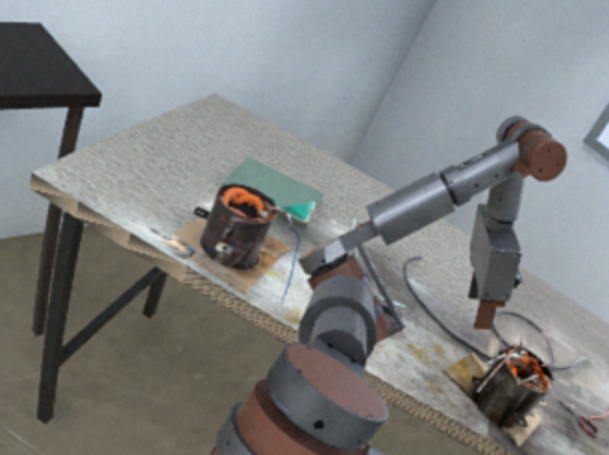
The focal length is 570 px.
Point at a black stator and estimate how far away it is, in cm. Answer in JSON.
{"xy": [224, 230], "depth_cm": 105.1}
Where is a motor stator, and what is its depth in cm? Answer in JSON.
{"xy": [519, 370], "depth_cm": 111.5}
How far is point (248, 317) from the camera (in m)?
1.064
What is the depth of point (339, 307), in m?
0.519
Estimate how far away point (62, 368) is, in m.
1.860
